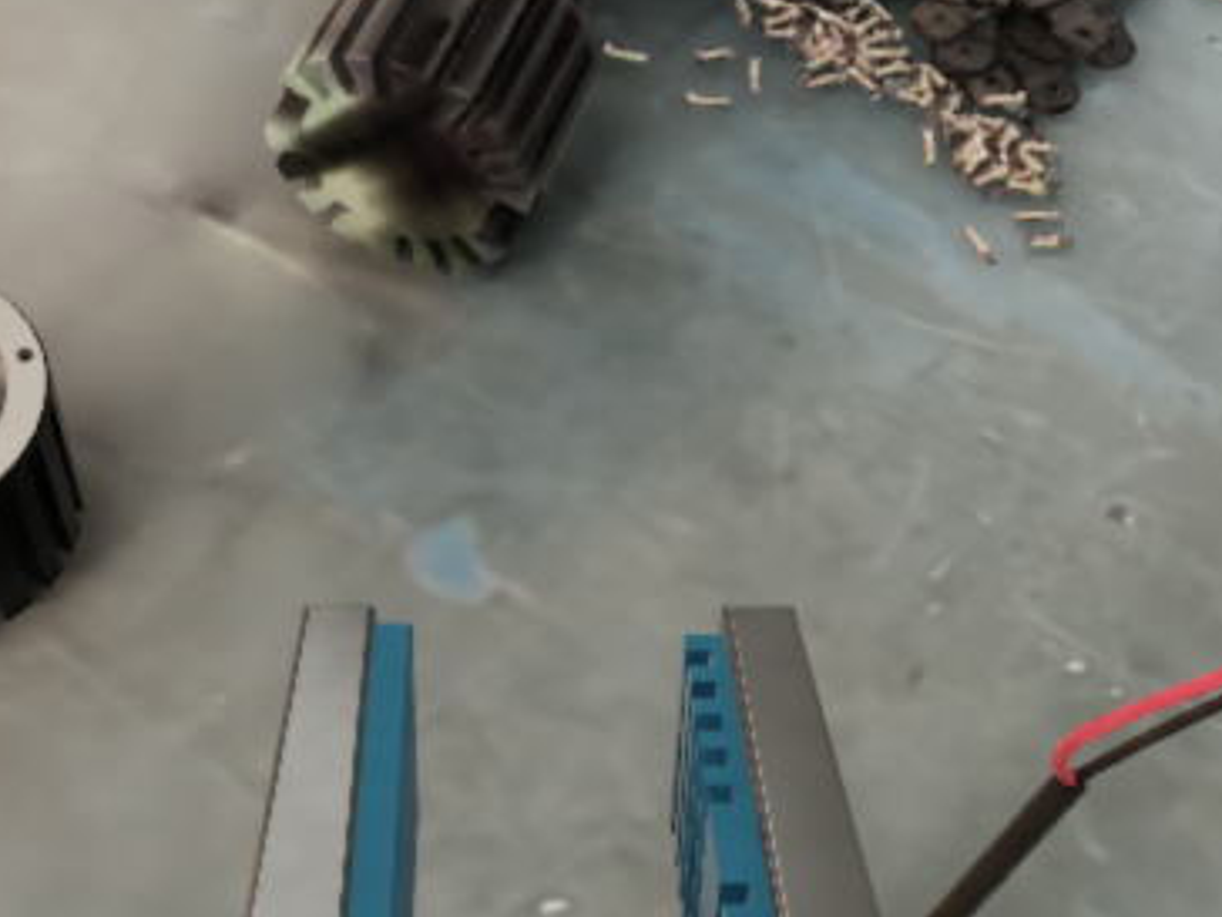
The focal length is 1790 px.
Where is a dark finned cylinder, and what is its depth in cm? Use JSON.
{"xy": [411, 122], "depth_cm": 30.8}
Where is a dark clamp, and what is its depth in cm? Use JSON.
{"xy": [1032, 75], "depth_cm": 36.9}
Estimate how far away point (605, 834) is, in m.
0.287
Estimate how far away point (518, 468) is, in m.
0.320
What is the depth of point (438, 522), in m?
0.314
